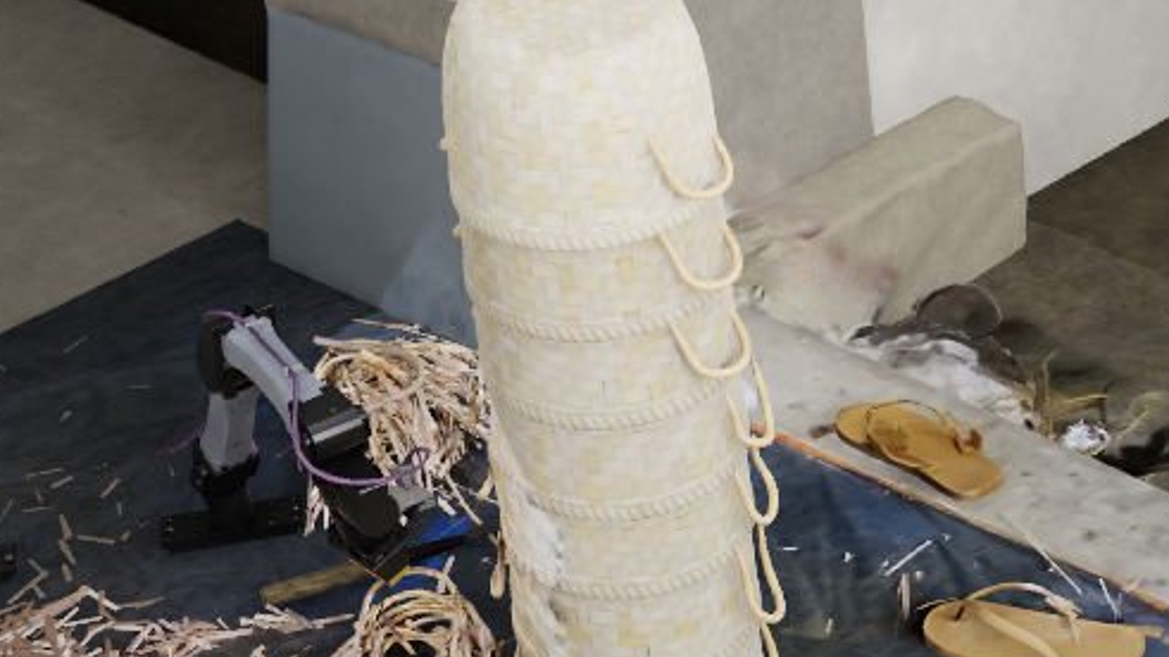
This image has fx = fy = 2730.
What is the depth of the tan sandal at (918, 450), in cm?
383.0
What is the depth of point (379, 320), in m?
4.232
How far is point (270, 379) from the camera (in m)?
3.326
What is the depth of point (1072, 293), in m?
4.382
